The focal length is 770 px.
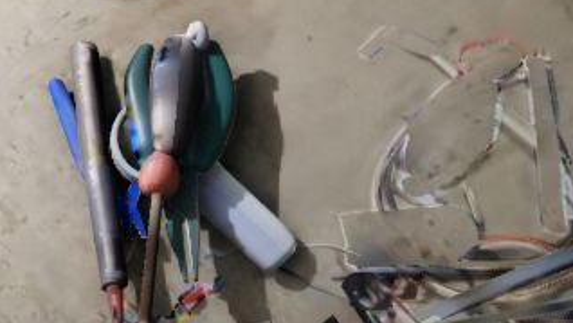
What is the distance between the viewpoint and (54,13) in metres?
0.533

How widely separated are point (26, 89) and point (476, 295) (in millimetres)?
318

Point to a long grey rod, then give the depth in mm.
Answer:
(94, 170), 461 mm

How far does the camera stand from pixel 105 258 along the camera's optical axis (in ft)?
1.429

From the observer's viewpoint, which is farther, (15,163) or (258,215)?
(15,163)

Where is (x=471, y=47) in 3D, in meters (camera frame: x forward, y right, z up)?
(0.516, 0.125, 0.077)

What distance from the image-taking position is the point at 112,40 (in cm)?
52.5

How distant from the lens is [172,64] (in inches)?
18.04

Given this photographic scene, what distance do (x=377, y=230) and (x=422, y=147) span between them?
0.063 m

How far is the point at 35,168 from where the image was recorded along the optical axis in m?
0.497

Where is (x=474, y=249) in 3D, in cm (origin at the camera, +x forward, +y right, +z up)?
(47.2, 11.7, -5.5)

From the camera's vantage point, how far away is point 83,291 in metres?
0.471

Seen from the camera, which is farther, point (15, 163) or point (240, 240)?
point (15, 163)

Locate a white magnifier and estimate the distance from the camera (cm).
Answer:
(235, 206), 46.3 cm

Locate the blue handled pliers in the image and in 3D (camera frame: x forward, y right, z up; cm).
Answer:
(60,98), at (49.5, -14.4, 4.0)

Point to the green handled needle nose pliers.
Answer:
[222,91]

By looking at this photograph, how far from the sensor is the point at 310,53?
0.518m

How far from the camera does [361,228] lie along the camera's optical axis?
0.478 metres

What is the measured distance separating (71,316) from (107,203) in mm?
74

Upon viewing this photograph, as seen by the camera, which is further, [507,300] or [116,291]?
[507,300]

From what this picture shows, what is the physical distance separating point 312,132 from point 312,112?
0.046 feet
